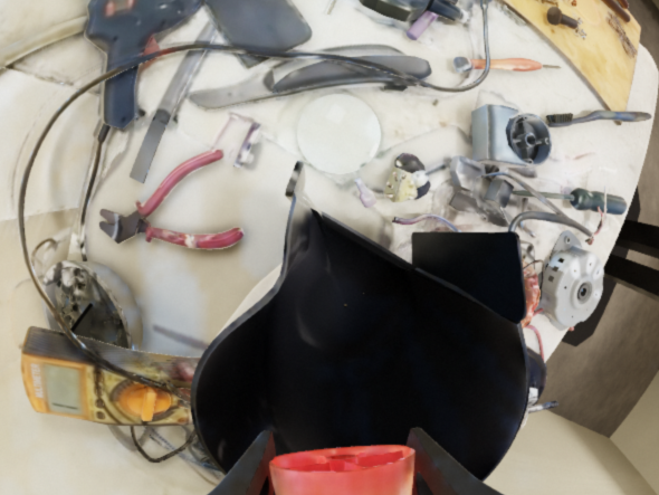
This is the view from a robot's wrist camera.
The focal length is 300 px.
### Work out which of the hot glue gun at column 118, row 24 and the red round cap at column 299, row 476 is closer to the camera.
The red round cap

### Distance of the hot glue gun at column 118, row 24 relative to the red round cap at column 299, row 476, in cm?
26.6 cm

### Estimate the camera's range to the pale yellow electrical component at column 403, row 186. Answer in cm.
19.5 cm

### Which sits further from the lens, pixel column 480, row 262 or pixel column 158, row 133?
Pixel column 158, row 133

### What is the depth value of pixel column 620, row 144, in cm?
20.1 cm

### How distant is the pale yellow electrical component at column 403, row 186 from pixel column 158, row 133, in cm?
19.5 cm

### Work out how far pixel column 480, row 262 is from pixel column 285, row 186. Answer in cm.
14.7 cm

